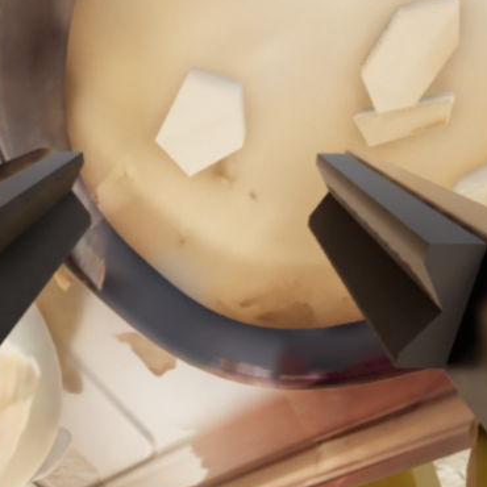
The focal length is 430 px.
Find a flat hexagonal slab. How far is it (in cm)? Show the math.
Location: (411, 29)
Edges: (381, 30), (440, 69)
Apparent size = sqrt((440 - 381)^2 + (69 - 30)^2) = 71 px
Physical size ≈ 2.8 cm
Distance = focal length * physical size / apparent size = 430 * 2.8 / 71 = 17.0 cm
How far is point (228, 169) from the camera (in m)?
0.21
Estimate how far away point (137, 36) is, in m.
0.19
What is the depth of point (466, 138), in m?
0.18
